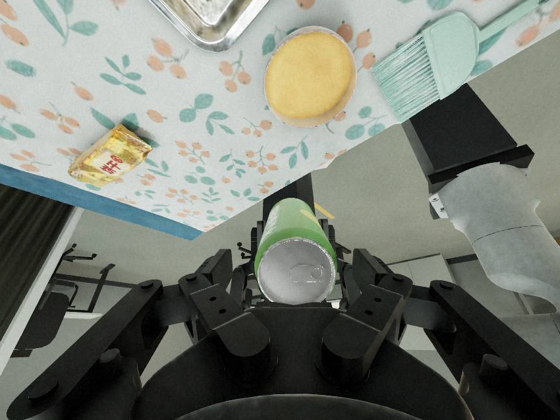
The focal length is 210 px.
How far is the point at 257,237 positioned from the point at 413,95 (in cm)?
32.8

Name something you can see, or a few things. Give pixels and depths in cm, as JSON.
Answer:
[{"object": "bowl", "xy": [317, 78], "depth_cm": 27.9}, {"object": "green can", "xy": [301, 256], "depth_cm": 13.4}, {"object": "mint green brush", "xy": [402, 85], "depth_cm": 31.6}, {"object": "gold snack package", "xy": [118, 157], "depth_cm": 38.3}]

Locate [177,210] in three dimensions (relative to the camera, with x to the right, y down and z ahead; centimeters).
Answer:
(-30.0, 0.1, 62.0)

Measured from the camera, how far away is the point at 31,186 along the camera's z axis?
1.731ft

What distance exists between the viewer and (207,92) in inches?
13.06

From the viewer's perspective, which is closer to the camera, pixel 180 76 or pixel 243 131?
pixel 180 76

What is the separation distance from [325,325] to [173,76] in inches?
14.76

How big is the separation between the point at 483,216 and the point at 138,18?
25.30 inches

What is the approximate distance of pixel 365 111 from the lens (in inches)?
14.10

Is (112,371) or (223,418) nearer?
(223,418)

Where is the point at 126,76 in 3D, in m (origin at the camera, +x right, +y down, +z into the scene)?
(-0.222, -0.192, 0.311)

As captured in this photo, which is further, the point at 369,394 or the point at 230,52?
the point at 230,52

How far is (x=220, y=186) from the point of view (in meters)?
0.528

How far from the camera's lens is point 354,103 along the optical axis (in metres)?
0.348

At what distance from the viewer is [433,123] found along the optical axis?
54.1 centimetres

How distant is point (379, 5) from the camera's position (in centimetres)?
24.8

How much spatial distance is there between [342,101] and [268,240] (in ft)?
0.822

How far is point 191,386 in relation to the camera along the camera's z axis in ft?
0.173
